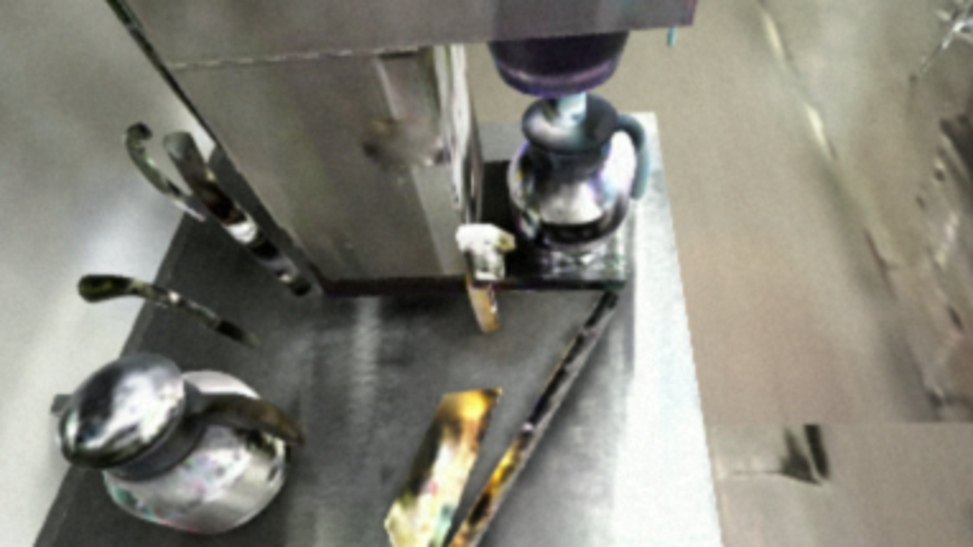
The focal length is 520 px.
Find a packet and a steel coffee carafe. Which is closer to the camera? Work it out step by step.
Packet: pixel (457, 428), depth: about 60.2 cm
Steel coffee carafe: pixel (182, 461), depth: about 49.7 cm
Compare the depths: 49.7 < 60.2
Closer to the camera: steel coffee carafe
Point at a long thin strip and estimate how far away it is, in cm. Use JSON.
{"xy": [589, 334], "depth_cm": 64.4}
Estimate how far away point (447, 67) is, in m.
0.537
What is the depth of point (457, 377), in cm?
65.7
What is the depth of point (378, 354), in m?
0.685
